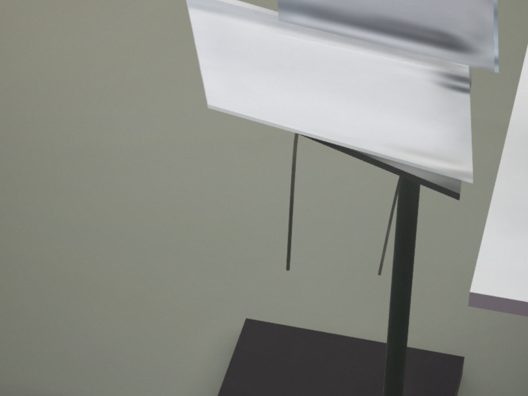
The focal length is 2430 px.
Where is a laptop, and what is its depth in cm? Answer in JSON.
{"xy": [362, 76], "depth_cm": 348.1}
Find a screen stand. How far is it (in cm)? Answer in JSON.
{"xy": [407, 370], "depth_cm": 418.7}
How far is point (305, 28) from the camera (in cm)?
357.5
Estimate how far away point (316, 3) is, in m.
3.53
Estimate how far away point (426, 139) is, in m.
3.36
